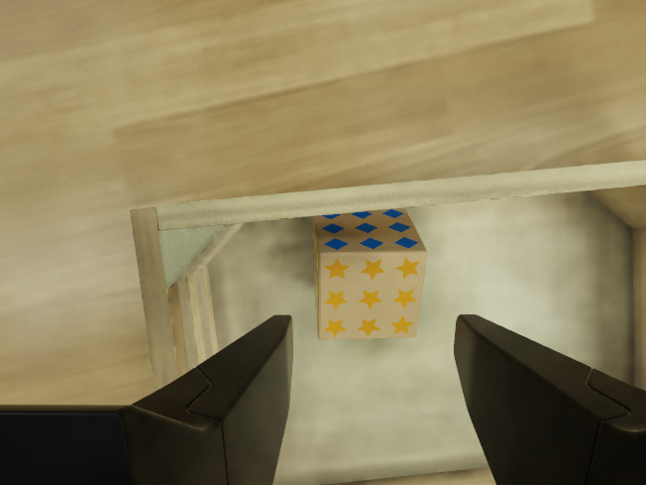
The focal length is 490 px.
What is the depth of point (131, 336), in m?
0.17
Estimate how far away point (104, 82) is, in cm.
16.4
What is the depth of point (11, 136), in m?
0.17
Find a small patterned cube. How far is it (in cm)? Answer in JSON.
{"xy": [361, 304], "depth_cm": 14.0}
